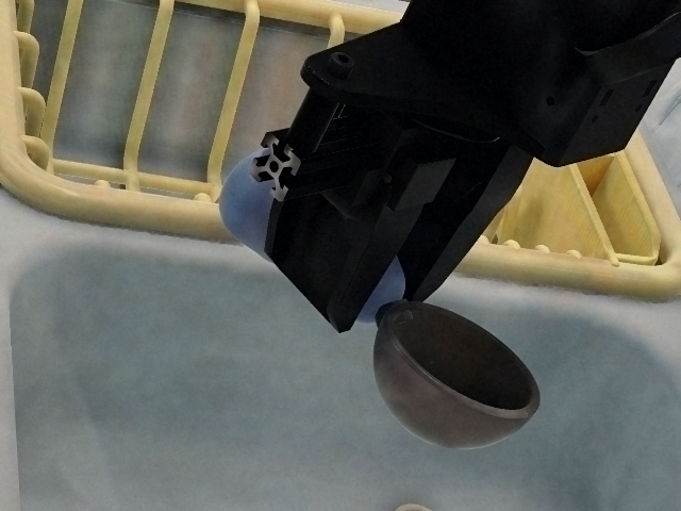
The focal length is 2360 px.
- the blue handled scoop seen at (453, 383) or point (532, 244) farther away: point (532, 244)
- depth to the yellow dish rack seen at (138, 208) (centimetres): 57
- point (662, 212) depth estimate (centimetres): 64
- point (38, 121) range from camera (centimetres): 60
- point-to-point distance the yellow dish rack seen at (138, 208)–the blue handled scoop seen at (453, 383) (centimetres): 10
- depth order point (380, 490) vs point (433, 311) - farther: point (380, 490)
